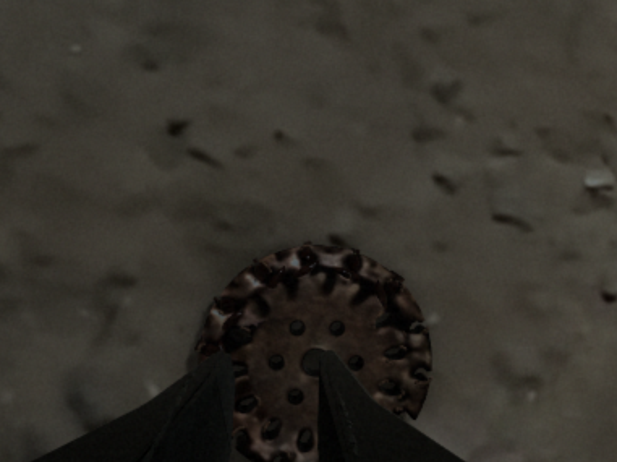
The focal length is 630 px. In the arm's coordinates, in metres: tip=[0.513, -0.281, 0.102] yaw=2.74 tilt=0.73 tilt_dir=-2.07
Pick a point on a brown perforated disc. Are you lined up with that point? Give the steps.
Brown perforated disc: pixel (272, 396)
Where the gripper would land if lowered vertically: (265, 270)
Offset right in the image ≈ 0.004 m
Offset up in the image ≈ -0.063 m
Image right, in the arm's axes = (cos(yaw), sin(yaw)) = (cos(2.74), sin(2.74)) = (-0.920, 0.391)
Image up, in the arm's axes = (-sin(yaw), cos(yaw)) = (-0.391, -0.920)
Move = offset right × image right + offset up × image up = 0.004 × (-0.920, 0.391) + (-0.063) × (-0.391, -0.920) = (0.021, 0.060) m
Target = tip + move = (0.513, -0.281) + (0.021, 0.060) = (0.534, -0.221) m
Distance to move = √(0.021² + 0.060²) = 0.064 m
Lined up (within 0.02 m)? 0.064 ≥ 0.02, so no
